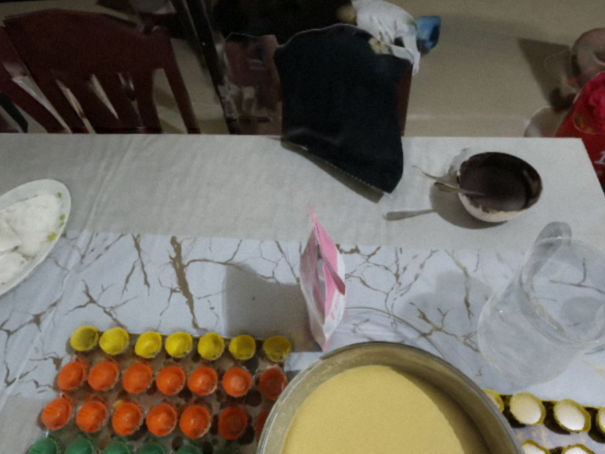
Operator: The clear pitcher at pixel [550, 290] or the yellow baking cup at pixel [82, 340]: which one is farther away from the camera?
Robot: The yellow baking cup
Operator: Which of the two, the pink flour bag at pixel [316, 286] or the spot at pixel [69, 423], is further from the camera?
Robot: The spot at pixel [69, 423]
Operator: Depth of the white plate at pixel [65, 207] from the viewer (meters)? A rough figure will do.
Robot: 0.81 m
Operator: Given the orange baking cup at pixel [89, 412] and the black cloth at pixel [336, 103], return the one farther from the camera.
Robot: The black cloth
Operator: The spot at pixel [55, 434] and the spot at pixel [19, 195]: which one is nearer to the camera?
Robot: The spot at pixel [55, 434]
